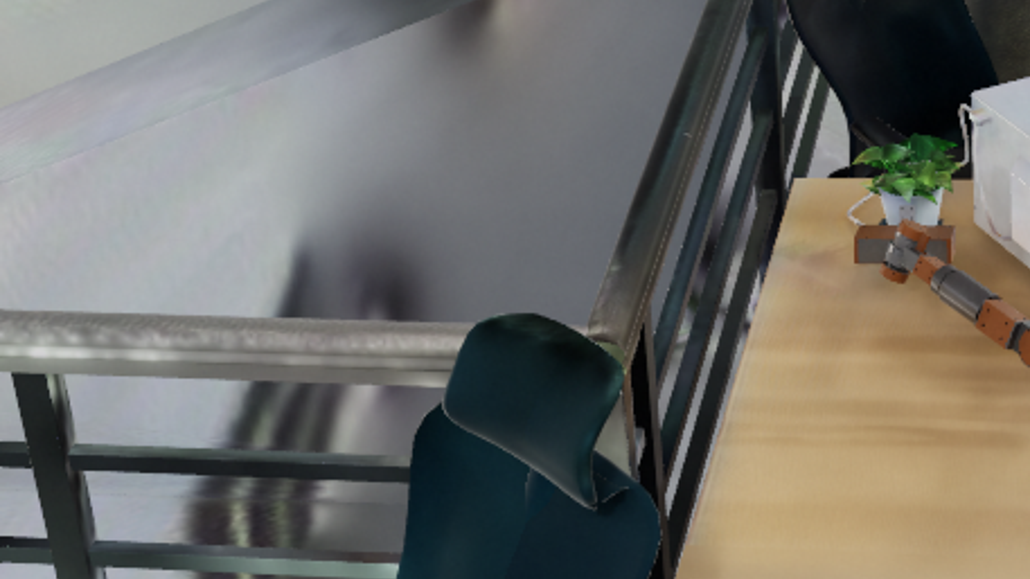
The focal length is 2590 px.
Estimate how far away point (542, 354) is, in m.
3.556
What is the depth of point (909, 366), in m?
4.078
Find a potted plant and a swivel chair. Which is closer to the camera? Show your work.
Potted plant: pixel (895, 181), depth ≈ 426.0 cm
Swivel chair: pixel (528, 485), depth ≈ 362.4 cm
Depths: 362.4 < 426.0
Closer: swivel chair
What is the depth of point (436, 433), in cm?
374.8
